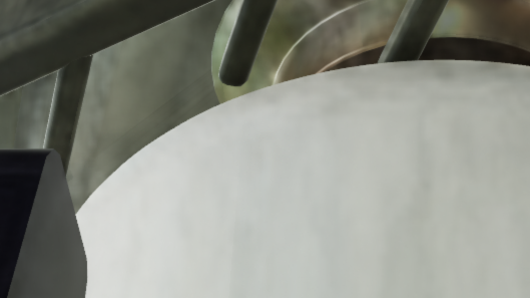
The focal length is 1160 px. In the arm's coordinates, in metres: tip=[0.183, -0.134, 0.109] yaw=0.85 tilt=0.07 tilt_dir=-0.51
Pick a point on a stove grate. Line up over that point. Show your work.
Stove grate: pixel (31, 46)
Where the gripper would land: above the image
Error right in the image ≈ -0.071 m
Error up in the image ≈ -0.095 m
Image right, in the arm's axes = (cos(yaw), sin(yaw)) = (cos(0.85), sin(0.85)) = (0.660, 0.751)
Image up, in the arm's axes = (-sin(yaw), cos(yaw)) = (-0.751, 0.660)
Move = error right × image right + error up × image up = -0.071 × (0.660, 0.751) + (-0.095) × (-0.751, 0.660) = (0.024, -0.116) m
Target = tip + move = (0.183, -0.134) + (0.024, -0.116) = (0.207, -0.250) m
Length of the move = √(0.024² + (-0.116)²) = 0.118 m
Already lined up (within 0.02 m)? 0.118 ≥ 0.02, so no
